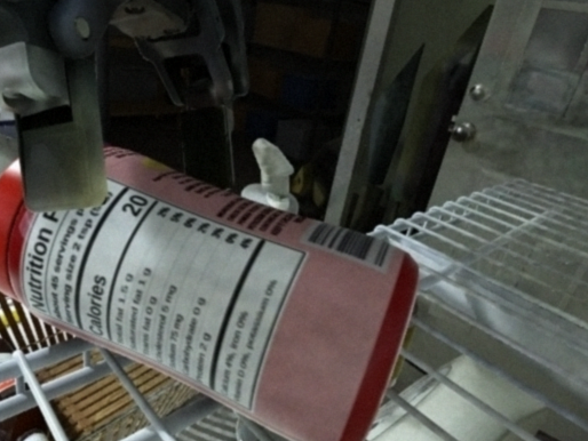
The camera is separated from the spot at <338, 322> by 10.8 cm.
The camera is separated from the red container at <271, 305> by 11.1 cm.
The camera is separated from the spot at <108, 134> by 120.5 cm.
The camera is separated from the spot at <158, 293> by 11.7 cm.
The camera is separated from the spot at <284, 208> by 59.8 cm.
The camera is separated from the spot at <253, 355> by 11.1 cm.
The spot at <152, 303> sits 11.8 cm from the camera.
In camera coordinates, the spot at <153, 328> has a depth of 11.9 cm.
